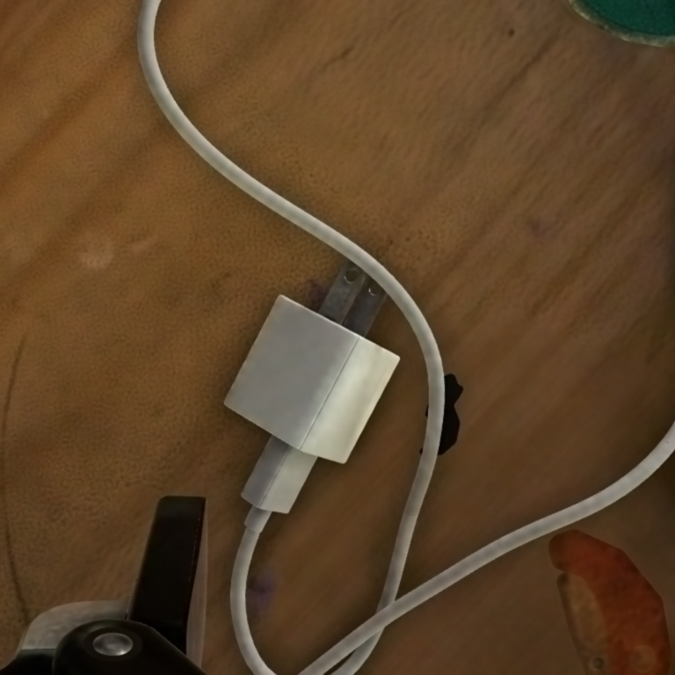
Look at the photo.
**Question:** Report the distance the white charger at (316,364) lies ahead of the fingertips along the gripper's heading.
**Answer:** approximately 7.3 cm

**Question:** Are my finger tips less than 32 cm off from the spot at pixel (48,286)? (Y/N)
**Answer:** Y

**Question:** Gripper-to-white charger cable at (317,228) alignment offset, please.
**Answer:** left: 2.0 cm and up: 3.5 cm

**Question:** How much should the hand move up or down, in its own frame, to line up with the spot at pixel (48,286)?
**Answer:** up: 1.5 cm

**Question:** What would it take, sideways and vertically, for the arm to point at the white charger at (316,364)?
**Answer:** left: 2.0 cm and up: 0.6 cm

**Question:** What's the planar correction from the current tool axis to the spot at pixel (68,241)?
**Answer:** left: 8.0 cm and up: 2.6 cm

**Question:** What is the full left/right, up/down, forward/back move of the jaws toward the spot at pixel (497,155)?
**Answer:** right: 2.6 cm, up: 4.6 cm and forward: 11.7 cm

